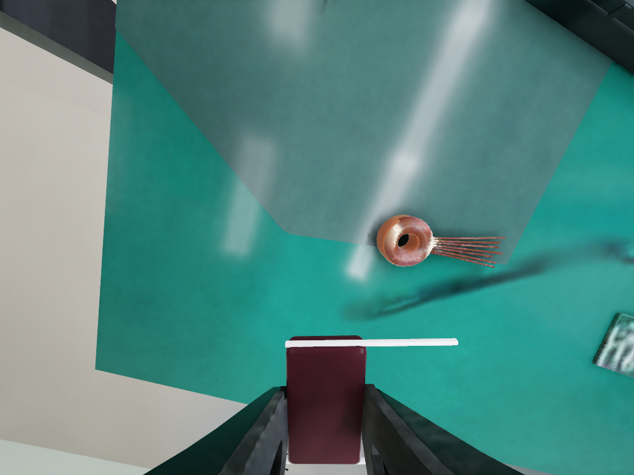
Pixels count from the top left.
The copper coil at (402,257) lies at roughly 0.125 m from the camera.
Of the dark red block at (337,415) and pixel (395,431), the shallower in depth is pixel (395,431).
Looking through the camera, pixel (353,352) is about 0.052 m away.
Taking depth into account, the copper coil at (402,257) and the dark red block at (337,415) are 0.091 m apart.
Looking at pixel (371,459) and pixel (389,233), the one further back is pixel (389,233).
The image puts pixel (86,17) at a depth of 0.160 m.
From pixel (353,352) to pixel (624,67) it is 0.220 m.
